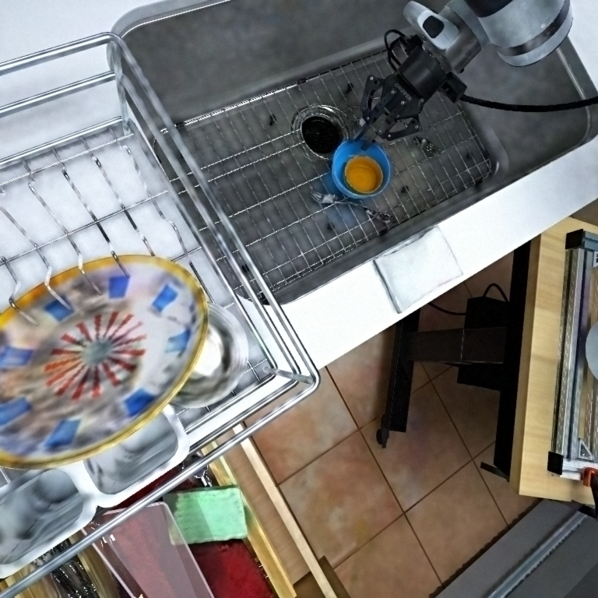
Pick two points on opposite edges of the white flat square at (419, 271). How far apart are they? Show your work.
Real span ≈ 7.0 cm
Endpoints: (405, 246), (430, 291)
Span in the image = sqrt((430 - 405)^2 + (291 - 246)^2) = 51 px
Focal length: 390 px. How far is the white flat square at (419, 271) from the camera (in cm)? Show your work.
Depth = focal length * real span / span in the image = 390 * 7.0 / 51 = 53.5 cm
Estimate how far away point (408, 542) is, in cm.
144.1
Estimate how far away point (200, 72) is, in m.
0.65
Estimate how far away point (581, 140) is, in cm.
68.6
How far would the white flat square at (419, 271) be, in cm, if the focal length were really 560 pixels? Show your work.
Depth = focal length * real span / span in the image = 560 * 7.0 / 51 = 76.9 cm
